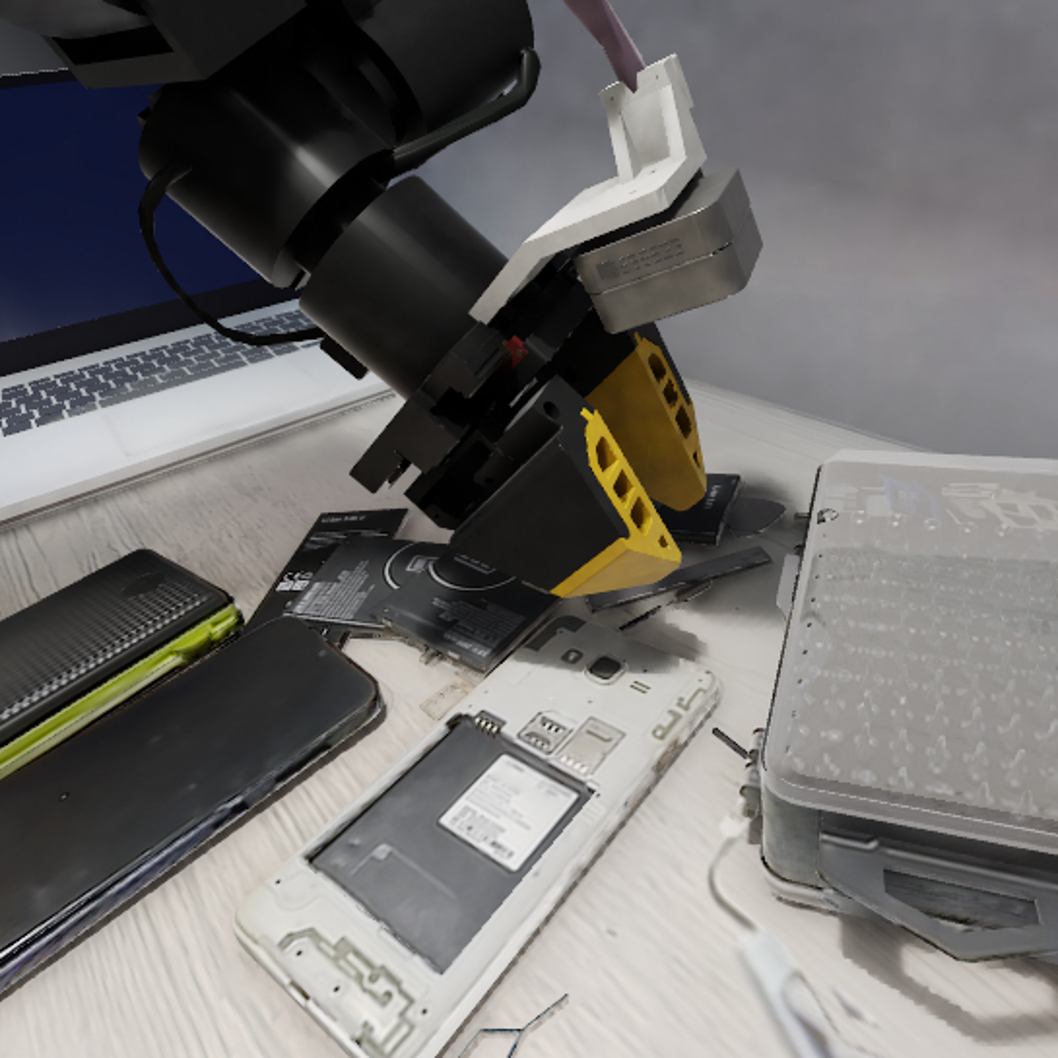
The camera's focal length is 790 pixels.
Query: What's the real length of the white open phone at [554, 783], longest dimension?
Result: 5.7 inches.
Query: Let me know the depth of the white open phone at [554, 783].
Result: 9.6 inches.
